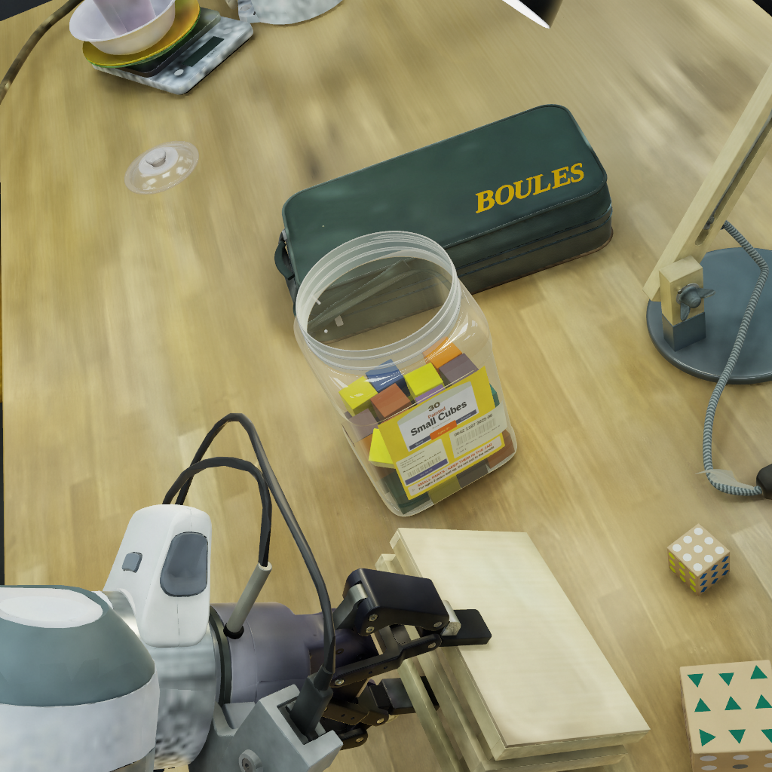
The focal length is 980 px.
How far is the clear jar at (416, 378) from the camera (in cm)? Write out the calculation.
True span ≈ 21.3 cm
Endpoints: (345, 242), (471, 483)
Apparent span = sqrt((471 - 345)^2 + (483 - 242)^2) = 272 px
Distance = focal length * true span / apparent span = 980 * 21.3 / 272 = 76.7 cm
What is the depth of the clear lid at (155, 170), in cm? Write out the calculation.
True span ≈ 9.5 cm
Endpoints: (126, 185), (197, 150)
Apparent span = sqrt((197 - 126)^2 + (185 - 150)^2) = 79 px
Distance = focal length * true span / apparent span = 980 * 9.5 / 79 = 117.8 cm
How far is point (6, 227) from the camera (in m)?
1.193
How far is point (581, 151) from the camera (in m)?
0.881
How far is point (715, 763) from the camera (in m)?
0.581
